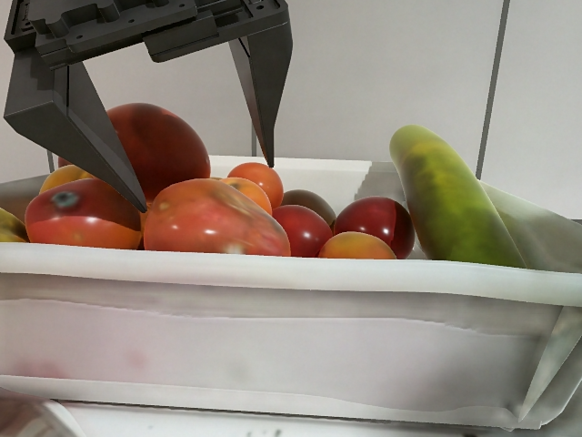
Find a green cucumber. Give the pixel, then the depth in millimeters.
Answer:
(456,192), 311 millimeters

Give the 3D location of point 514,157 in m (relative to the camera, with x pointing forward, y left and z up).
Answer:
(0.586, -0.333, 0.090)

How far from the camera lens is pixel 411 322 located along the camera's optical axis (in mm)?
197

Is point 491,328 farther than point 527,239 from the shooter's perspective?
No

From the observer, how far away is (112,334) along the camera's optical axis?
213 mm

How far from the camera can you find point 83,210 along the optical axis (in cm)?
21.9

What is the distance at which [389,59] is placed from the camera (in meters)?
0.565

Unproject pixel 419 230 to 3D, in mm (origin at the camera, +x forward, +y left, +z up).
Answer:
(321, -105, -10)

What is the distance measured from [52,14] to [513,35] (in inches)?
23.01

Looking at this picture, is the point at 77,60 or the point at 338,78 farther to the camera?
the point at 338,78

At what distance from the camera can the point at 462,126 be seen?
58.0cm

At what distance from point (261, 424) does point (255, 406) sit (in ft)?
0.034

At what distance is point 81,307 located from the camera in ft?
0.684

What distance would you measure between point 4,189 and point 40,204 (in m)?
0.125

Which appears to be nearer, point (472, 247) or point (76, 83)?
point (76, 83)

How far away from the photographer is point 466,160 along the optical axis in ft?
1.947

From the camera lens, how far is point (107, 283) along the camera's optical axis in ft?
0.666

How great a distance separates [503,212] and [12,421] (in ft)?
1.178
